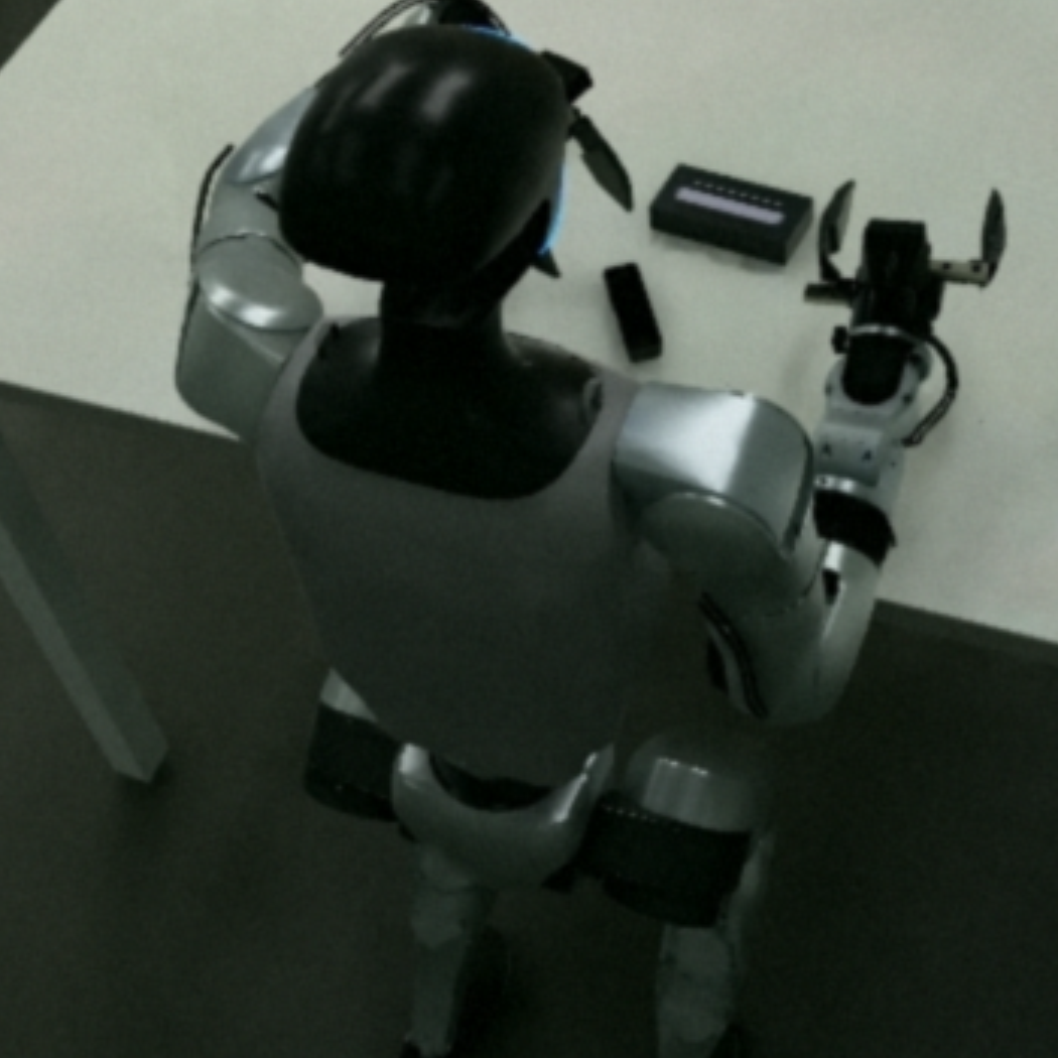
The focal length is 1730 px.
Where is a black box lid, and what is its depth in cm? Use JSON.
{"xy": [769, 237], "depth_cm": 126.7}
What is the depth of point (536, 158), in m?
0.75
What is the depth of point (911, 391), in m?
1.06
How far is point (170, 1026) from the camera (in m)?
1.80
